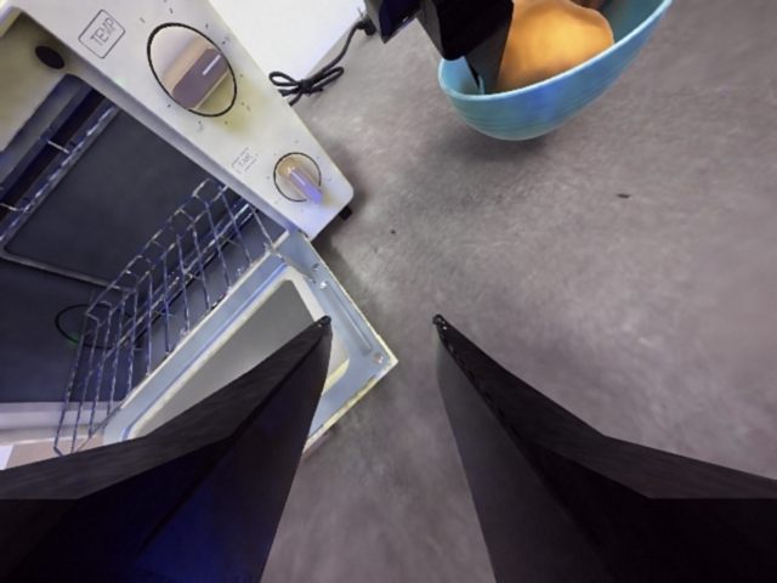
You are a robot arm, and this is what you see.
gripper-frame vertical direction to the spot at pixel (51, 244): Down
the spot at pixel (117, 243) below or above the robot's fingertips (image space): Above
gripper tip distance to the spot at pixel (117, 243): 416 millimeters
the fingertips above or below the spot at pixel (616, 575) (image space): Above
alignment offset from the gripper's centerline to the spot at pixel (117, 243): Left by 353 millimeters, then down by 32 millimeters
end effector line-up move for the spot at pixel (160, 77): Left by 117 millimeters, then up by 101 millimeters
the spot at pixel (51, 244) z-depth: 277 millimeters
